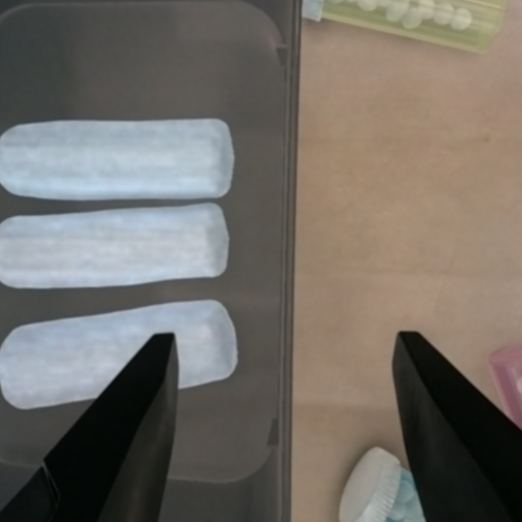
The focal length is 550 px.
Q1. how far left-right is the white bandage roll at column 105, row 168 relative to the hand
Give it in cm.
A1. The side-to-side move that centers the gripper on the white bandage roll at column 105, row 168 is 5.5 cm left.

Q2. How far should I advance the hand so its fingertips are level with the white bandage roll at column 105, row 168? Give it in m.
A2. In the gripper's forward direction, the gap from the tips to the white bandage roll at column 105, row 168 measures 0.082 m.

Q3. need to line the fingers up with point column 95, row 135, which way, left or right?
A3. With the gripper as reference, point column 95, row 135 sits to the left.

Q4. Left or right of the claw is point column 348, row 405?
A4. The side of the gripper that point column 348, row 405 is on is the right.

